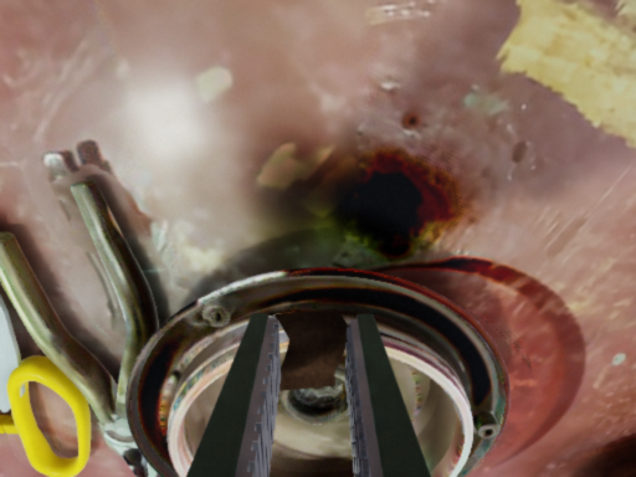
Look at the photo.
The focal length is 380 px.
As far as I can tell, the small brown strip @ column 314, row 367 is 11.6 cm from the camera.
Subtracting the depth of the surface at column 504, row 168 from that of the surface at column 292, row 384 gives -4.7 cm.
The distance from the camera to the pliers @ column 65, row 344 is 19.2 cm.
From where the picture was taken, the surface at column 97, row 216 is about 16.1 cm away.
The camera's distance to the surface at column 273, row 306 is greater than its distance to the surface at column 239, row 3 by 3.2 cm.
